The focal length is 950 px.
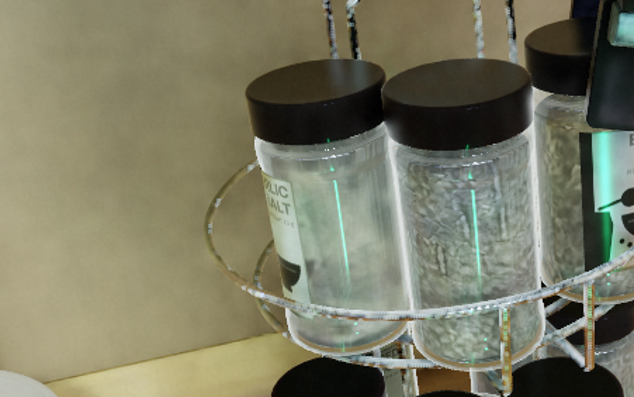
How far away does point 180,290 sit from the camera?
50.2 centimetres

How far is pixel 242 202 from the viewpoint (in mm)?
490

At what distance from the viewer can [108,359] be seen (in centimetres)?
51.0

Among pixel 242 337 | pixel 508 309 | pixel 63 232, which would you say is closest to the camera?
pixel 508 309

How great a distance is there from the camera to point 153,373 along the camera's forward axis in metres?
0.514

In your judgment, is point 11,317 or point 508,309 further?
point 11,317

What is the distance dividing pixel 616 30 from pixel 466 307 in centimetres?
9.1

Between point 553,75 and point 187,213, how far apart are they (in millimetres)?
245

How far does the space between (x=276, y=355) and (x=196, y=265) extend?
0.225 ft

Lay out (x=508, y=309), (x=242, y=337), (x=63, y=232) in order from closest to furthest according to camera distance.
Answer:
(x=508, y=309) → (x=63, y=232) → (x=242, y=337)

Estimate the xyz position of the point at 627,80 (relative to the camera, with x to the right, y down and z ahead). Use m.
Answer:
(0.087, -0.033, 0.260)

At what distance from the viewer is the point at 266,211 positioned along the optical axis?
1.618 feet

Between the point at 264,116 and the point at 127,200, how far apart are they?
0.695 feet

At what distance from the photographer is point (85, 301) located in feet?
1.629

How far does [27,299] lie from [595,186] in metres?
0.308

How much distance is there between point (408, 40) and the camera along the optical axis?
47.2cm

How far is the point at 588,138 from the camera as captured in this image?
293 millimetres

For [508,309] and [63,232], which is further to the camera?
[63,232]

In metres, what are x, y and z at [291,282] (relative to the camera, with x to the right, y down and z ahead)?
(-0.008, 0.027, 0.313)

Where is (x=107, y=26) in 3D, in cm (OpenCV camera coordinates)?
(-9.7, -8.0, 45.1)

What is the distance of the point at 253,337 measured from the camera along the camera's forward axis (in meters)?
0.516

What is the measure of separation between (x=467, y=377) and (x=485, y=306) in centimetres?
26.4
